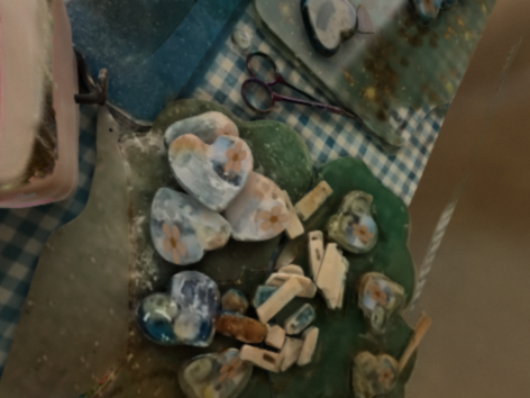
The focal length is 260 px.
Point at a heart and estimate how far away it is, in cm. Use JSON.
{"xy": [215, 189], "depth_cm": 16.0}
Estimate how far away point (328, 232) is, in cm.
21.0
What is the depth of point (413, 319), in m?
0.404
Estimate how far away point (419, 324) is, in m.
0.254
